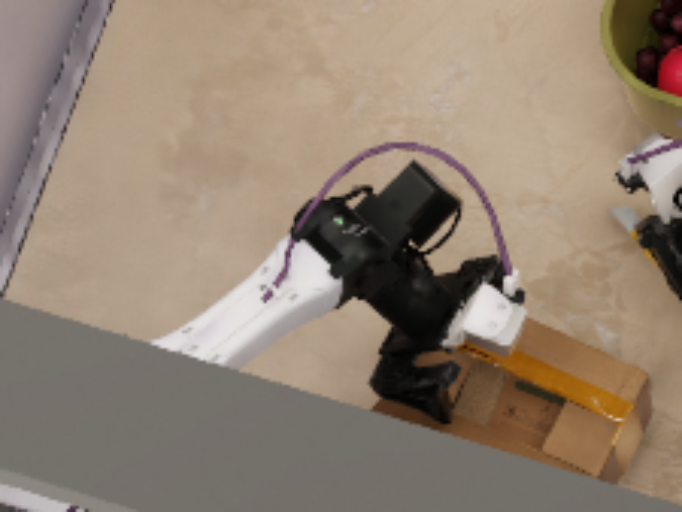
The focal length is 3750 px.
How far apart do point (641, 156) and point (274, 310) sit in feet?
1.389

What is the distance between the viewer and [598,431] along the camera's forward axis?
3390mm

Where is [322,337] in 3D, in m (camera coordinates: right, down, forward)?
(-0.017, 0.078, 3.587)

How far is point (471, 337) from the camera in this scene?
127.72 inches

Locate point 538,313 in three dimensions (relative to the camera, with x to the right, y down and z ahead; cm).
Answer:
(18.8, 5.5, 357.2)

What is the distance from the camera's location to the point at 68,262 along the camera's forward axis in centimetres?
363.8

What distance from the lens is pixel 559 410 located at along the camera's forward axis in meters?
3.432

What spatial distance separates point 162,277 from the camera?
142.64 inches

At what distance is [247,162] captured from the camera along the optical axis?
3650mm

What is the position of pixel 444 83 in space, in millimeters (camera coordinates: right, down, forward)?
(100, -168, 3653)

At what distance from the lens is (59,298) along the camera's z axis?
3628 mm

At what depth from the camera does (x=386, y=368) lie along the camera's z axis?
3332 millimetres

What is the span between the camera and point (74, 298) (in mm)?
3626
